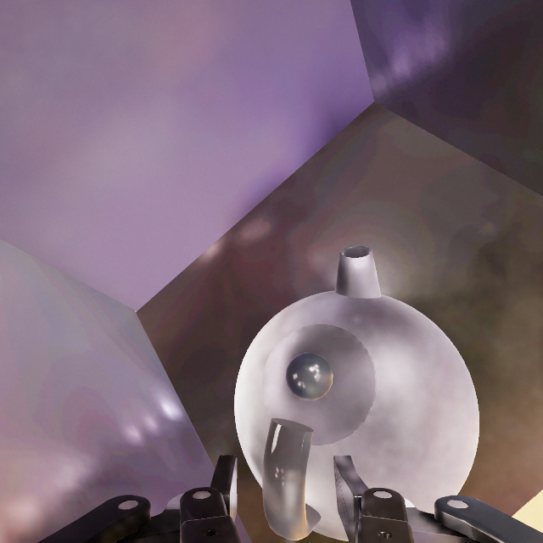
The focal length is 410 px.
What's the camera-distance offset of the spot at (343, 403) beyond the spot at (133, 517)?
approximately 0.063 metres
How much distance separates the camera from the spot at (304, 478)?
approximately 0.154 metres
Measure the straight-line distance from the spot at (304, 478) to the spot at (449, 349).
approximately 0.095 metres
